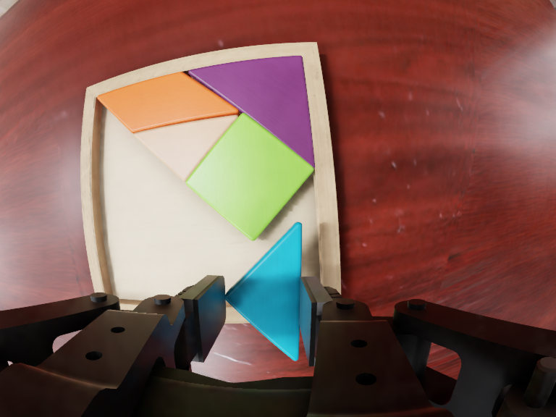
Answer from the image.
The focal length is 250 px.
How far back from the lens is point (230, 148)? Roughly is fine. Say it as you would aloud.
thirteen centimetres
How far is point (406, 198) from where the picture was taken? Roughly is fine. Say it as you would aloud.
fourteen centimetres
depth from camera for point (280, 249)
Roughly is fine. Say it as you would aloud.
ten centimetres
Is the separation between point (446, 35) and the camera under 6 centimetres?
no
